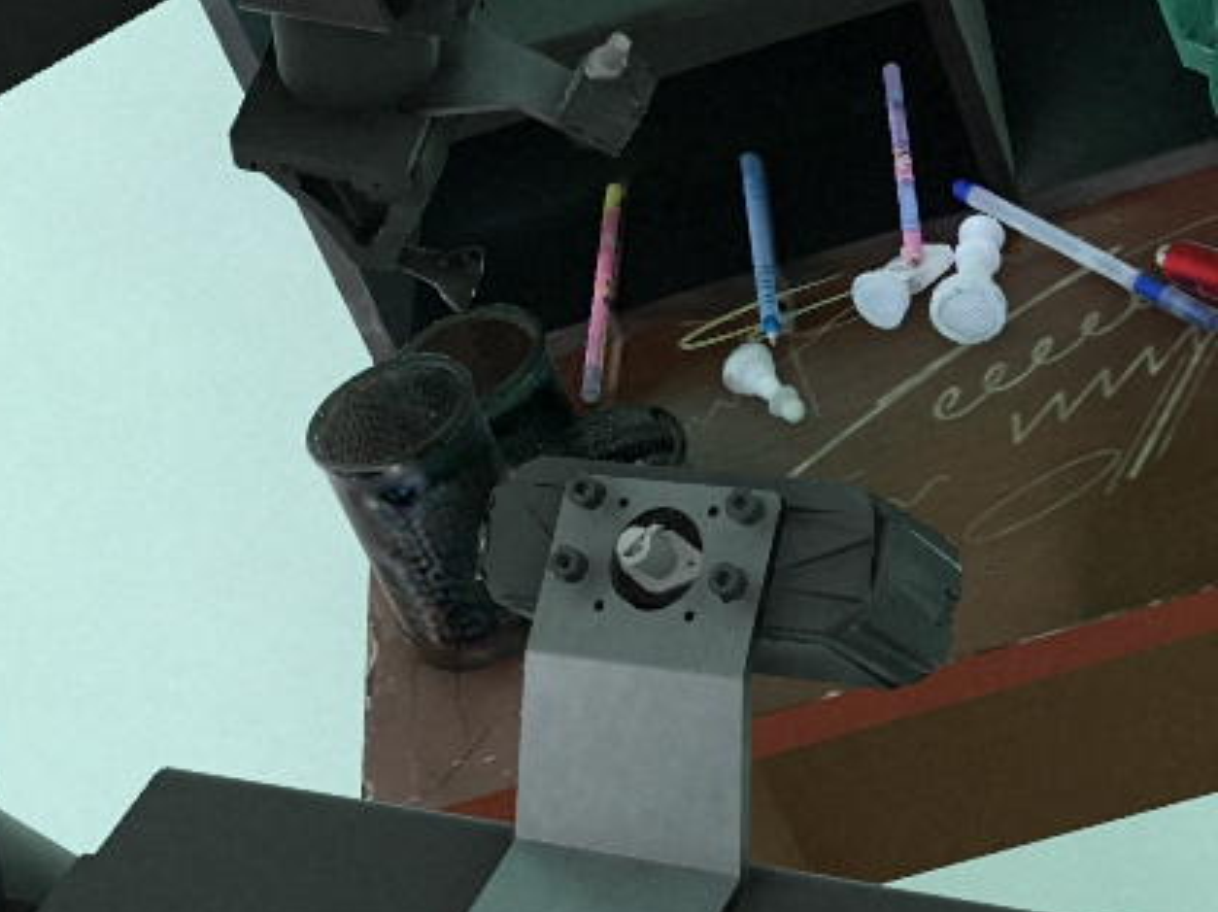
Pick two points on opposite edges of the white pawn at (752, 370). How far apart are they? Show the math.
Actual size ≈ 3.1 cm
Edges: (728, 357), (797, 396)
Apparent size = √((797 − 728)² + (396 − 357)²) = 79 px
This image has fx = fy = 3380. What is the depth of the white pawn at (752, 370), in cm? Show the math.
Distance from the camera = focal length × actual size ÷ apparent size = 3380 × 3.1 ÷ 79 = 132.6 cm
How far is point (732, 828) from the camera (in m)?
0.636
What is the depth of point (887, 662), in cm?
64.7
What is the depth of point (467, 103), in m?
1.167
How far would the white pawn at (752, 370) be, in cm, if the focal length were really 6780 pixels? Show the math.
Distance from the camera = focal length × actual size ÷ apparent size = 6780 × 3.1 ÷ 79 = 266.1 cm
